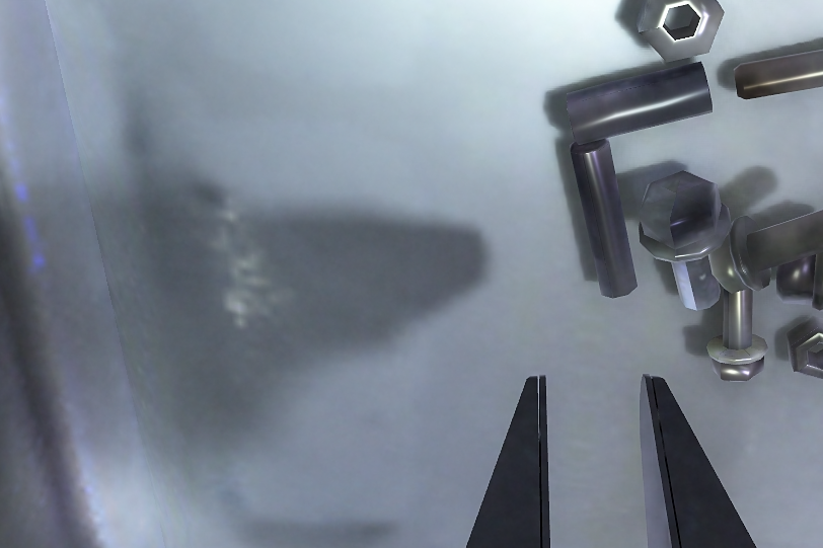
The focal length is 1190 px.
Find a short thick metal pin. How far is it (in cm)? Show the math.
Location: (691, 100)
Edge pixels: (569, 119), (708, 85)
Size in pixels = sqrt((708 - 569)**2 + (119 - 85)**2) = 143 px
Actual size ~ 1.5 cm
Depth = focal length * actual size / size in pixels = 1190 * 1.5 / 143 = 12.5 cm
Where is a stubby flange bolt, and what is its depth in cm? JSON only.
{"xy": [685, 203], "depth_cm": 13.3}
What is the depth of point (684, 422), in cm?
11.1
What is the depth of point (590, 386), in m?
0.155
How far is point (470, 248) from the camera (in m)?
0.145
